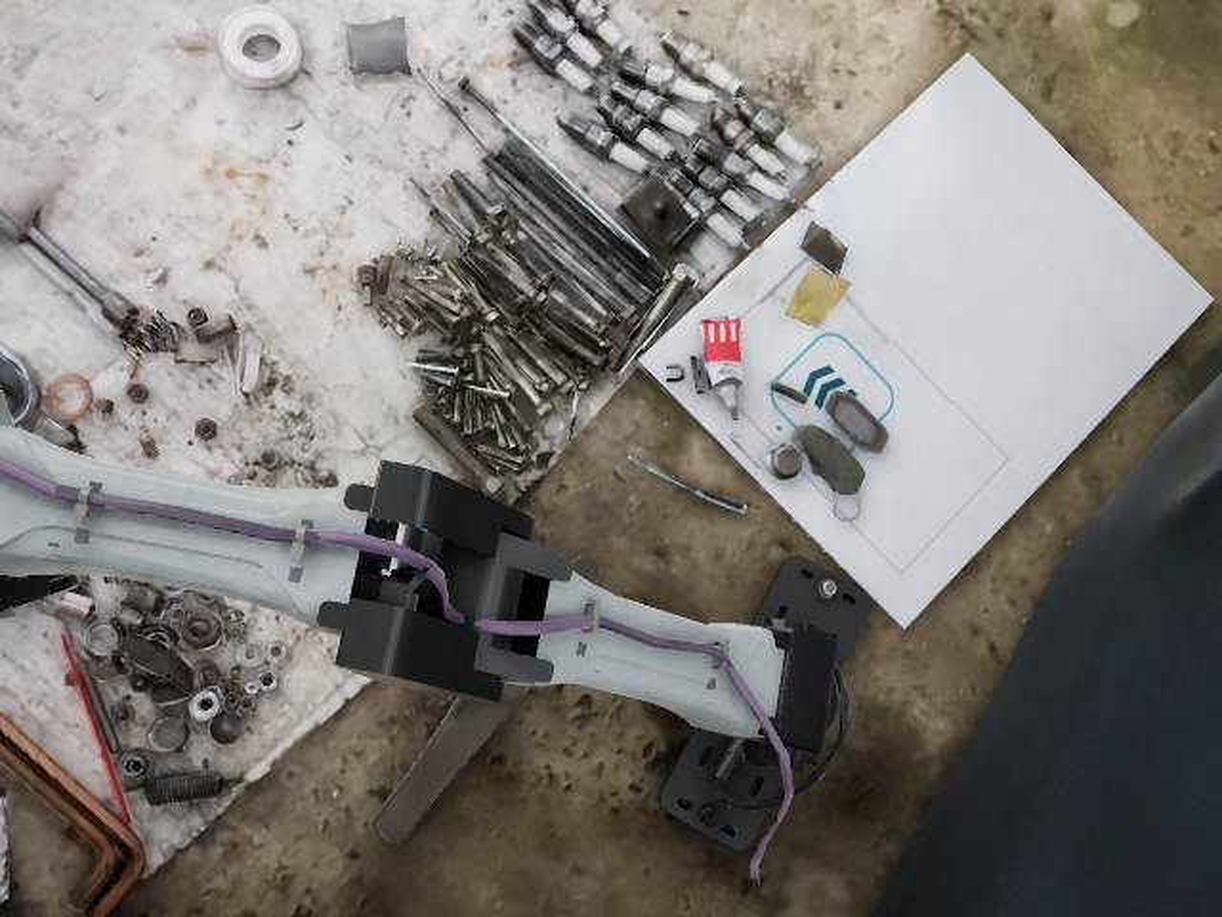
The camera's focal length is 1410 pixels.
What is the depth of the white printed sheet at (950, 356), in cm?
104.4
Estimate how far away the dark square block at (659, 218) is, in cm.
104.7
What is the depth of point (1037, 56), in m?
1.108
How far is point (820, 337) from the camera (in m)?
1.026
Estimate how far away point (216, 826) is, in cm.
91.1
